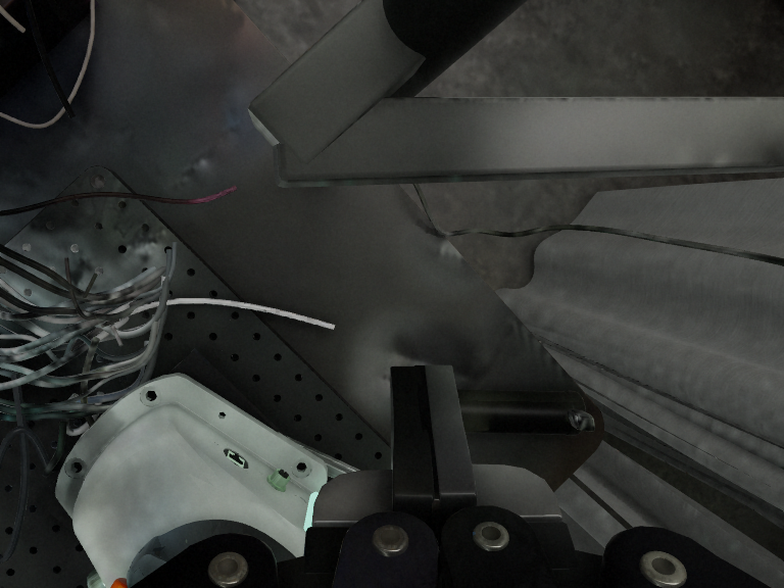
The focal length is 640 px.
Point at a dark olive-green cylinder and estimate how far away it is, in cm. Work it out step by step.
Pixel: (486, 403)
Edges: (525, 433), (526, 391)
Apparent size = √((526 - 525)² + (433 - 391)²) = 42 px
Physical size ≈ 3.8 cm
Depth = focal length · physical size / apparent size = 640 · 3.8 / 42 = 57.9 cm
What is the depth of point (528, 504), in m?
0.090
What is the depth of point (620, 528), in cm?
79.4
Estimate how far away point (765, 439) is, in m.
0.705
